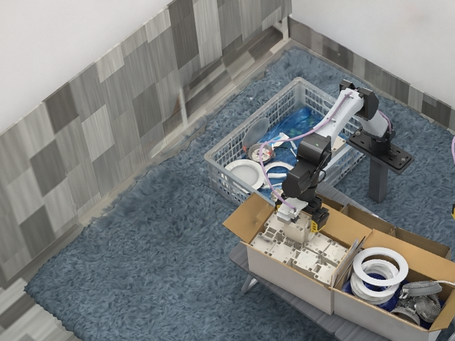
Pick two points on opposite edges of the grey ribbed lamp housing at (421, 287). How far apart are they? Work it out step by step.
True size ≈ 10.4 cm
Edge pixels: (400, 291), (439, 285)
Size in pixels = √((439 - 400)² + (291 - 285)²) = 39 px
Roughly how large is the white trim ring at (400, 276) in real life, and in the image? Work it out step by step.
True size ≈ 14.9 cm
Edge pixels: (353, 266), (408, 266)
Size in pixels = 408 - 353 = 55 px
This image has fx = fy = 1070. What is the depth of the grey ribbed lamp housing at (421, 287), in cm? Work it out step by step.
Depth = focal length × true size / size in pixels = 1070 × 10.4 / 39 = 285.3 cm
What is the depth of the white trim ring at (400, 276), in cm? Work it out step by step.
Depth = focal length × true size / size in pixels = 1070 × 14.9 / 55 = 289.9 cm
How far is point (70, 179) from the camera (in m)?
3.43
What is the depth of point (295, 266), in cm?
296.2
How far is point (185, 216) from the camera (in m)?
3.53
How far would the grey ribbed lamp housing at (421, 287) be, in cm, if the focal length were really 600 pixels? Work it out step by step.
Depth = focal length × true size / size in pixels = 600 × 10.4 / 39 = 160.0 cm
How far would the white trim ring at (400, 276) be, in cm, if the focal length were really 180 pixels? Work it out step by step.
Depth = focal length × true size / size in pixels = 180 × 14.9 / 55 = 48.8 cm
